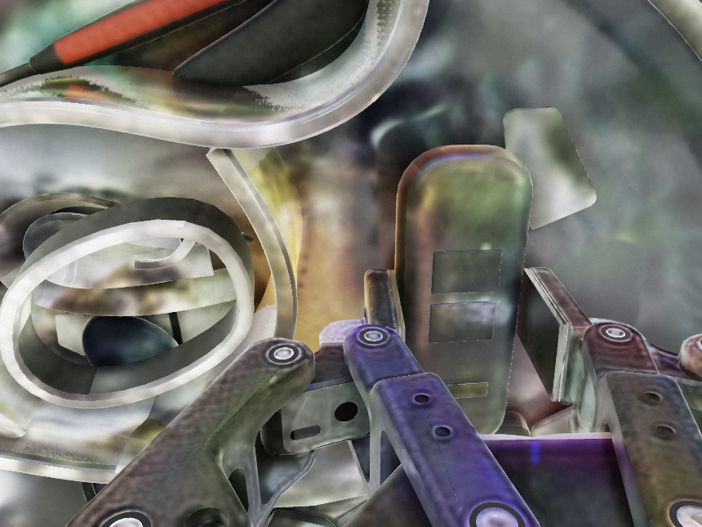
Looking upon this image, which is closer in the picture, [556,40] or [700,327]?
[556,40]

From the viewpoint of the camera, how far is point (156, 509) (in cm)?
8.1

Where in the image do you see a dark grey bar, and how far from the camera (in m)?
(307, 15), 0.143 m

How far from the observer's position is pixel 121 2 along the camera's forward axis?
0.489ft

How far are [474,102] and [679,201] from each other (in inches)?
2.47

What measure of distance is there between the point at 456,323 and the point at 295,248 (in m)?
0.05

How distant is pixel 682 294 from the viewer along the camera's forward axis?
0.583 ft

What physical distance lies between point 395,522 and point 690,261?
134 mm

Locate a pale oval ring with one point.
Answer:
(188,365)

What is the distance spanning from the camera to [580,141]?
0.16 meters

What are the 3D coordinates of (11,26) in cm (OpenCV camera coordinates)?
(-8.0, -5.6, 15.0)

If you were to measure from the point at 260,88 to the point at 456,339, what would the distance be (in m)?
0.09

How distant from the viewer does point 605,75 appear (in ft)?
0.49

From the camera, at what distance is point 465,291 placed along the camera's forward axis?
16.0 cm

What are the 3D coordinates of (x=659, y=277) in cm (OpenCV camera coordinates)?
(9.4, 0.4, 17.9)

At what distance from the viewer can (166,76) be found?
0.16 metres

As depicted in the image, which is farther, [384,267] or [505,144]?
[384,267]

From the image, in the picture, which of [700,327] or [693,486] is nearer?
[693,486]

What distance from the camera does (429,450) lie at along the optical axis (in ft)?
0.28
